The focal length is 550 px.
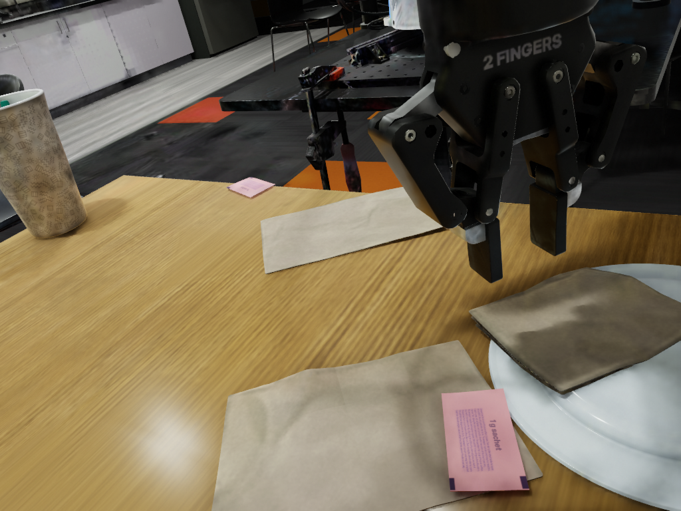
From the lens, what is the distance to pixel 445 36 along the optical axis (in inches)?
8.71

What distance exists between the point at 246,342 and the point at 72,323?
0.17 m

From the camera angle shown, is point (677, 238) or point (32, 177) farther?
point (32, 177)

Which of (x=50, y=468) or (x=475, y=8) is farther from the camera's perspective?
(x=50, y=468)

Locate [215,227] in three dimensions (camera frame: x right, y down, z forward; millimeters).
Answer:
(-128, -29, 560)

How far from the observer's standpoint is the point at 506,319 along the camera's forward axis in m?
0.34

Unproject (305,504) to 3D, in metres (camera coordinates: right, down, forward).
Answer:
(-0.017, 0.121, 0.267)

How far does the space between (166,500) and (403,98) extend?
52.7cm

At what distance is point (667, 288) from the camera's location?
336 mm

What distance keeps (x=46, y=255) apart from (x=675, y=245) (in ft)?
1.90

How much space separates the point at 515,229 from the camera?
448 millimetres

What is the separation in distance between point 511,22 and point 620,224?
276 millimetres

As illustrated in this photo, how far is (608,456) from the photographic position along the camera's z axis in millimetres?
256

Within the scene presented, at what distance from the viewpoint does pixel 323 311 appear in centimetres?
40.1

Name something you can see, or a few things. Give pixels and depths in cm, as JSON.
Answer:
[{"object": "pink packet", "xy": [484, 457], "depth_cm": 26.6}, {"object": "brown napkin", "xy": [624, 325], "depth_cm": 31.5}]

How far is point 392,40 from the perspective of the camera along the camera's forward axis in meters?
0.83

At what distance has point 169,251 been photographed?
53.2 cm

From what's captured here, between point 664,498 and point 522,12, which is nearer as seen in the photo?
point 522,12
